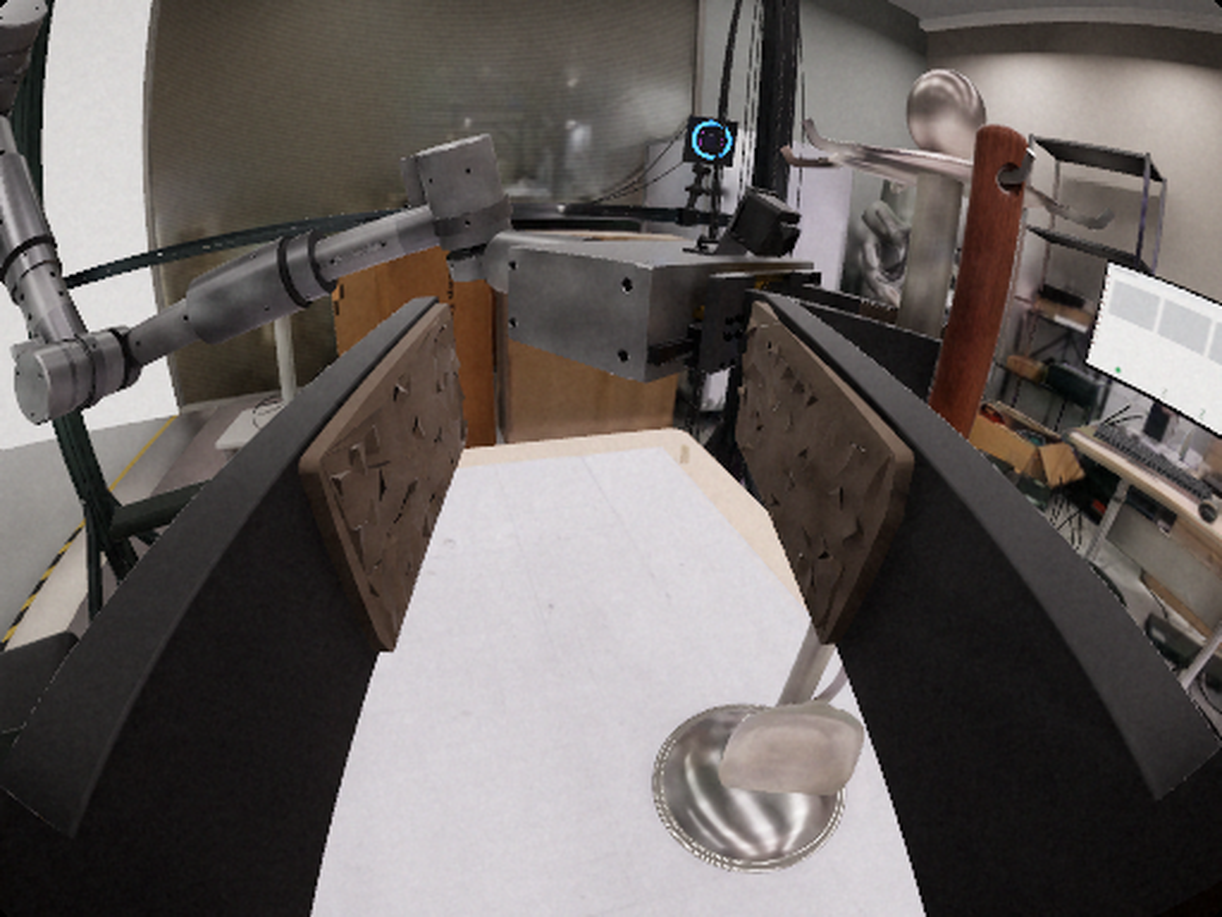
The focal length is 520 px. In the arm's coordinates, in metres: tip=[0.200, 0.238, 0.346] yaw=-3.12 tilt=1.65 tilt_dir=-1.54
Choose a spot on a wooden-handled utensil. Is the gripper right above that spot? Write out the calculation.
Wooden-handled utensil: at (953, 380)
Where the gripper would land: (582, 914)
Gap right in the picture ≈ 0.105 m
Gap up in the picture ≈ 0.044 m
Picture right, in the arm's axes = (cos(yaw), sin(yaw)) = (cos(-3.12), sin(-3.12)) = (-1.000, -0.022)
Picture up, in the arm's axes = (-sin(yaw), cos(yaw)) = (0.022, -1.000)
Move = gap right · picture right + gap up · picture up = 0.105 · (-1.000, -0.022) + 0.044 · (0.022, -1.000) = (-0.104, -0.046) m
Goal = tip + move = (0.200, 0.238) + (-0.104, -0.046) = (0.096, 0.192) m
Length of the move = √((-0.104)² + (-0.046)²) = 0.114 m
Lined up (within 0.02 m)? 0.114 ≥ 0.02, so no
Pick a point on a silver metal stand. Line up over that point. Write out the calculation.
Silver metal stand: at (934, 120)
Where the gripper would land: (582, 914)
Gap right in the picture ≈ 0.112 m
Gap up in the picture ≈ 0.087 m
Picture right, in the arm's axes = (cos(yaw), sin(yaw)) = (cos(-3.12), sin(-3.12)) = (-1.000, -0.022)
Picture up, in the arm's axes = (-sin(yaw), cos(yaw)) = (0.022, -1.000)
Move = gap right · picture right + gap up · picture up = 0.112 · (-1.000, -0.022) + 0.087 · (0.022, -1.000) = (-0.110, -0.089) m
Goal = tip + move = (0.200, 0.238) + (-0.110, -0.089) = (0.090, 0.149) m
Length of the move = √((-0.110)² + (-0.089)²) = 0.141 m
Lined up to begin with (within 0.02 m)? 0.141 ≥ 0.02, so no
